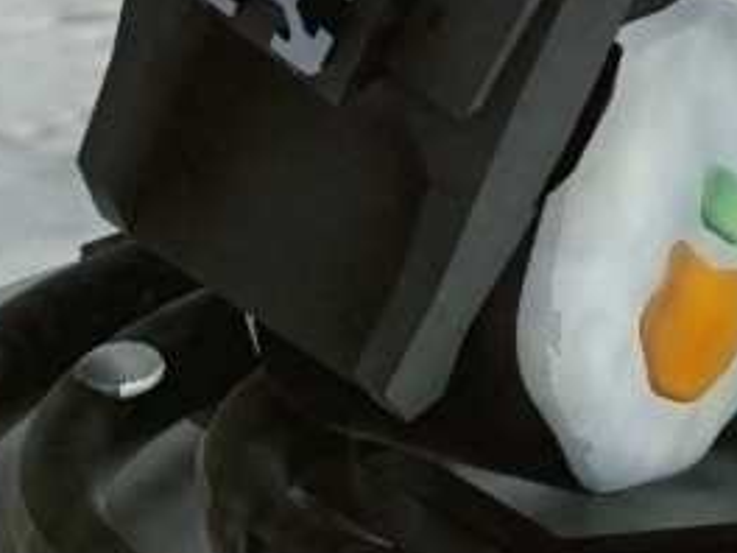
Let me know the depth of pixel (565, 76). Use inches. The range from the camera to pixel (565, 76) is 18.9 in.
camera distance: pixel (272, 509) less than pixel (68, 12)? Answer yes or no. yes
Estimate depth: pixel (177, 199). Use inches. The image puts pixel (177, 199) at a depth of 20.0 in.
